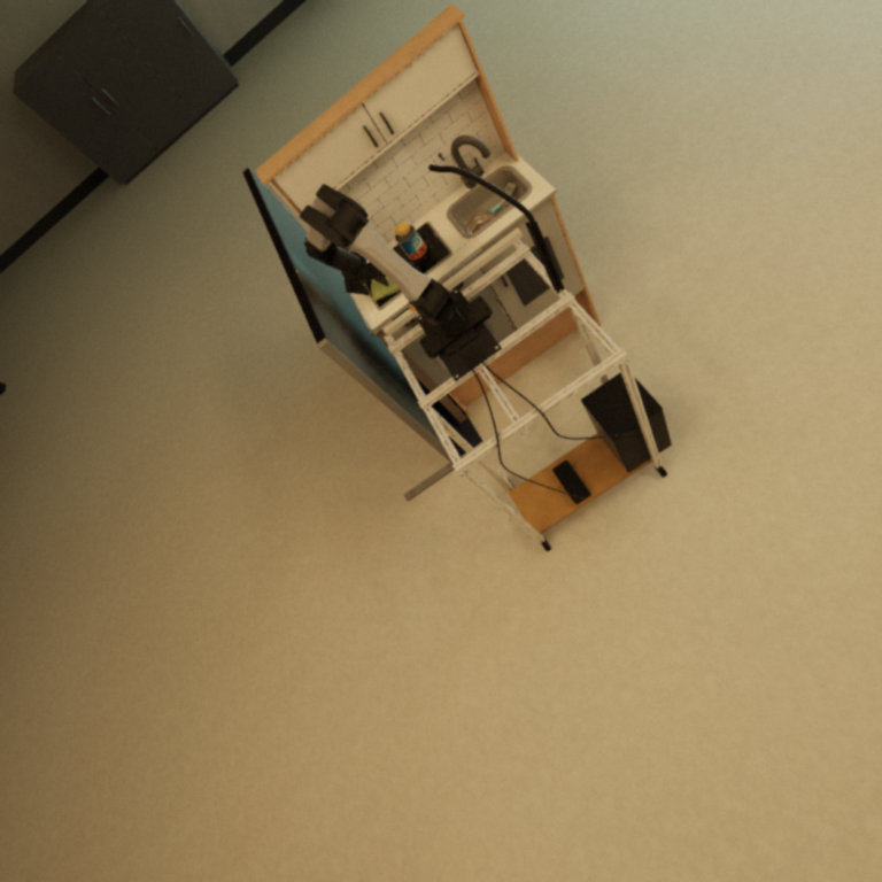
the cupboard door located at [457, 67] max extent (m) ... 0.29
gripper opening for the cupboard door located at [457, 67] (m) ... 0.12
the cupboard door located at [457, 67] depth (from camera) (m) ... 1.44
